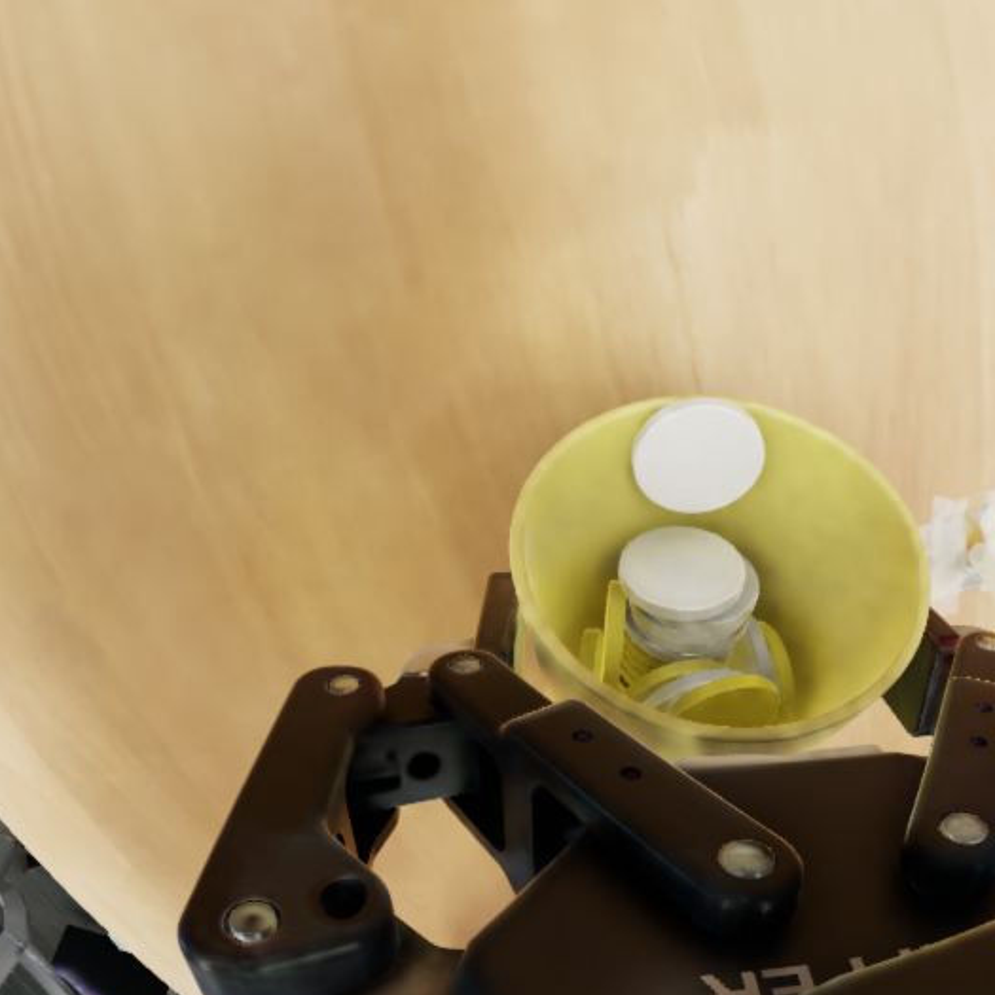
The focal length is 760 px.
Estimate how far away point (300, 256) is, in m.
0.180
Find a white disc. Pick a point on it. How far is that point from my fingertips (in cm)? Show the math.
Where the fingertips would meet: at (688, 593), depth ≈ 17.1 cm
White disc: at (721, 440), depth ≈ 15.5 cm
Forward = object depth - fingertip depth = 15.5 - 17.1 = -1.6 cm
Right of the fingertips ≈ 0.4 cm
Down from the fingertips ≈ -3.4 cm
Straight-line distance = √(forward² + right² + down²) = √((-1.6)² + 0.4² + (-3.4)²) = 3.8 cm
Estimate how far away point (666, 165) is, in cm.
17.3
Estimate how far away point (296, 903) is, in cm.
6.6
